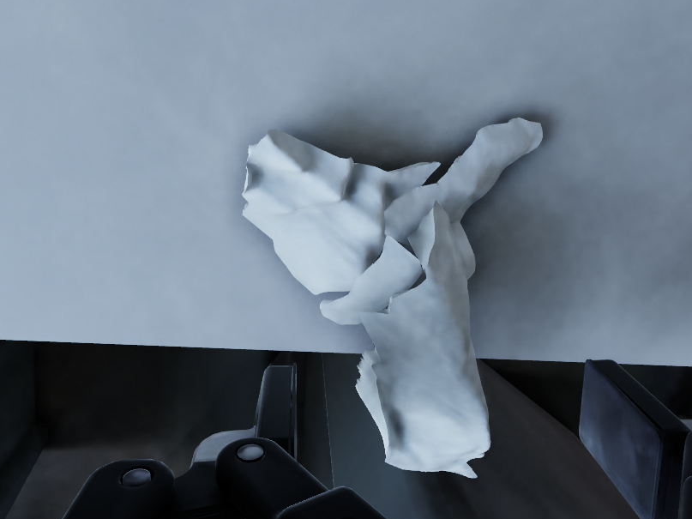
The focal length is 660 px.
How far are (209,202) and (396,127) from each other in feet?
0.171

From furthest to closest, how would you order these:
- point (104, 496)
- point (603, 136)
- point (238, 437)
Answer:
point (603, 136) > point (238, 437) > point (104, 496)

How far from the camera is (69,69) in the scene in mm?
159

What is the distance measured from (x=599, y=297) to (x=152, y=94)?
0.436 feet

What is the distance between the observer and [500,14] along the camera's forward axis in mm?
164

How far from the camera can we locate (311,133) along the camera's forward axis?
0.168 m

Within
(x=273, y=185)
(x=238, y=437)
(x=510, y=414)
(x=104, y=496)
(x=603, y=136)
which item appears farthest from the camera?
(x=510, y=414)

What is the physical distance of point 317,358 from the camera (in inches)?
29.77

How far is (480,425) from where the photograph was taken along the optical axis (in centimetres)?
14.6

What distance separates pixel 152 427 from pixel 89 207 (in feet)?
2.501

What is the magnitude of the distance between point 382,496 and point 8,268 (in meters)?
0.274

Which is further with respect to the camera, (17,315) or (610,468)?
(17,315)

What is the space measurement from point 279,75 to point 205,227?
4.4 centimetres

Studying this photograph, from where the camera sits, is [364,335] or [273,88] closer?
[273,88]

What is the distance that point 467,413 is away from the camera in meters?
0.146

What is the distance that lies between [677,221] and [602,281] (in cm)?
2.6

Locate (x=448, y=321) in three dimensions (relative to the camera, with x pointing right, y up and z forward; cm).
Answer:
(2.3, -1.4, 14.5)

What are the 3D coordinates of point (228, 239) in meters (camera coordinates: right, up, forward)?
(-0.031, 0.005, 0.174)

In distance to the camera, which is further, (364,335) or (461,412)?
(364,335)

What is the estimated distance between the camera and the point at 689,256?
18.6cm

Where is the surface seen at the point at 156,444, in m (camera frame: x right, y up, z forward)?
(-0.252, -0.246, 0.875)

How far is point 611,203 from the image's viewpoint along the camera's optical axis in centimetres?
18.0

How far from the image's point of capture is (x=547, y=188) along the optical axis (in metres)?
0.177
